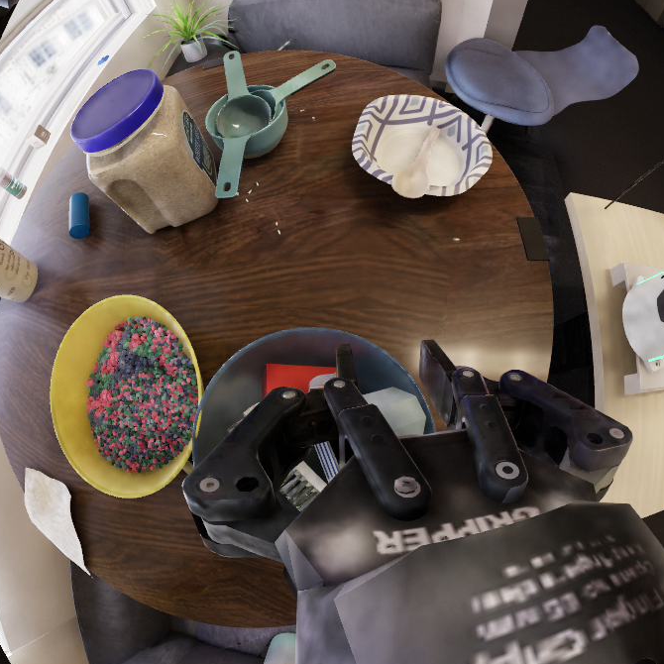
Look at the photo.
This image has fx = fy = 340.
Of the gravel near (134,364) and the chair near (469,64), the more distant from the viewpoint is the chair.
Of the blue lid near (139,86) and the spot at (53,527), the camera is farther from the spot at (53,527).
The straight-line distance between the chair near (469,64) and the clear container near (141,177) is 65.9 inches.
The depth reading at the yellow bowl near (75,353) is 10.7 inches.
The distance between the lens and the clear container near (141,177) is 9.9 inches.
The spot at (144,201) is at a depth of 11.5 inches.
